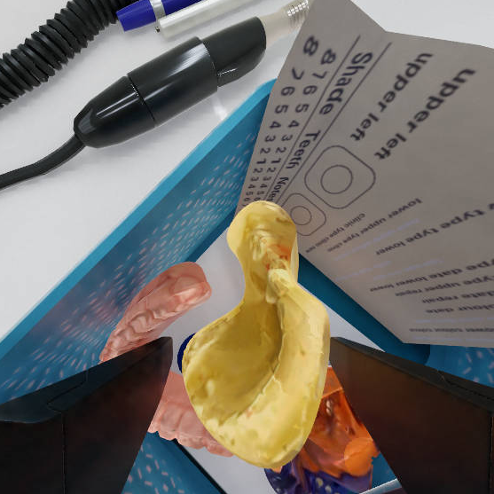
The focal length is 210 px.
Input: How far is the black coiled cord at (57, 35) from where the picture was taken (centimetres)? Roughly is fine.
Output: It's 13 centimetres away.
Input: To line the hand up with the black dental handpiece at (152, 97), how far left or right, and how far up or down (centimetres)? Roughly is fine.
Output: Just 5 centimetres to the left and 12 centimetres up.
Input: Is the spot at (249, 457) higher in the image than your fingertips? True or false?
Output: False.
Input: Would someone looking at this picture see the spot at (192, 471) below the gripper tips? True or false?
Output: True.
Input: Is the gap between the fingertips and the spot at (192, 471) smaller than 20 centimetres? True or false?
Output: True.
